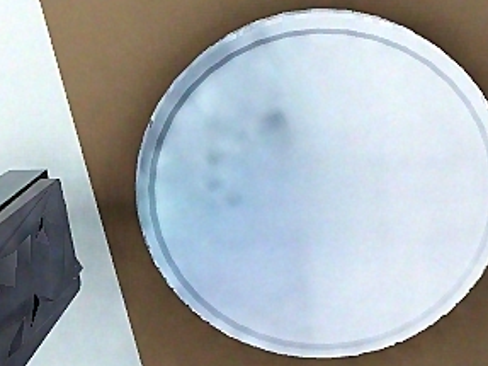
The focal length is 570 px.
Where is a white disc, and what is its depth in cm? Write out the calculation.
Pixel: (242, 177)
Opposite edges: (195, 312), (449, 57)
Apparent size = √((449 - 195)² + (312 - 57)²) = 360 px
Real size ≈ 4.9 cm
Distance = focal length × real size / apparent size = 570 × 4.9 / 360 = 7.8 cm
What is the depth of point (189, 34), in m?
0.074
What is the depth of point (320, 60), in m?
0.070
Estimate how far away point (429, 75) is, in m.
0.071
